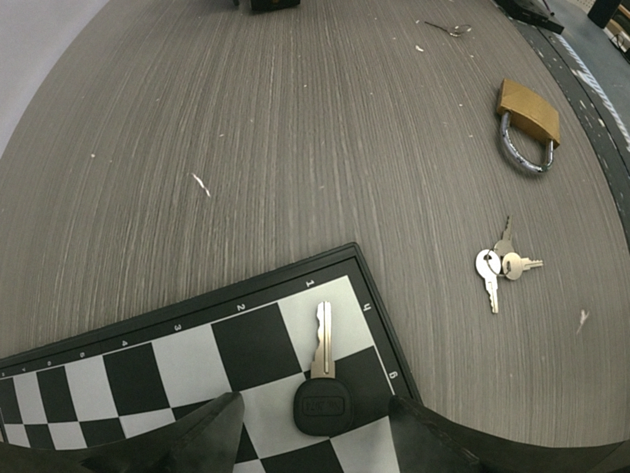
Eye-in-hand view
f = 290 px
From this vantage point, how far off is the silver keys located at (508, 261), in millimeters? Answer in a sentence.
The silver keys located at (508, 261) has a depth from the camera of 161 millimeters.
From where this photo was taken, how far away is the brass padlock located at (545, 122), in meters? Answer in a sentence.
From where the picture was taken, the brass padlock located at (545, 122) is about 0.188 meters away.
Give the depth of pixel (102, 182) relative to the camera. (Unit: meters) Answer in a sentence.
In camera coordinates, pixel (102, 182) has a depth of 0.187 meters.
